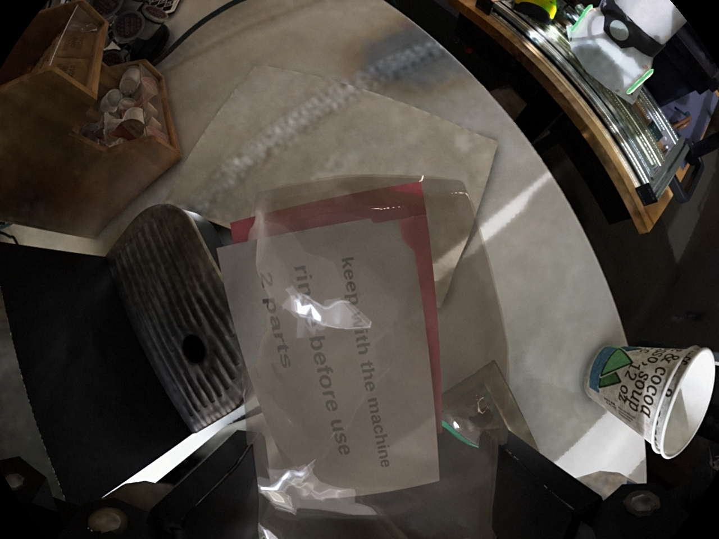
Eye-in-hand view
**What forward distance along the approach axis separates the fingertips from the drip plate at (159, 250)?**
13.6 centimetres

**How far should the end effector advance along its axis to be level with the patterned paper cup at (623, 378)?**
9.6 centimetres

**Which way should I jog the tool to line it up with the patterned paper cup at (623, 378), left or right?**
right

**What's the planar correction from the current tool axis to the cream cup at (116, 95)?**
left: 30.7 centimetres and up: 28.6 centimetres

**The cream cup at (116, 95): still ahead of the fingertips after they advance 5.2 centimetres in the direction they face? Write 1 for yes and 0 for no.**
1

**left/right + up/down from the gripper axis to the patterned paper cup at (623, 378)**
right: 21.7 centimetres and down: 2.7 centimetres

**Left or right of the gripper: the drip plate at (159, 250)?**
left

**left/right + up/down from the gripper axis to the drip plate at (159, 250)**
left: 17.9 centimetres and up: 8.7 centimetres

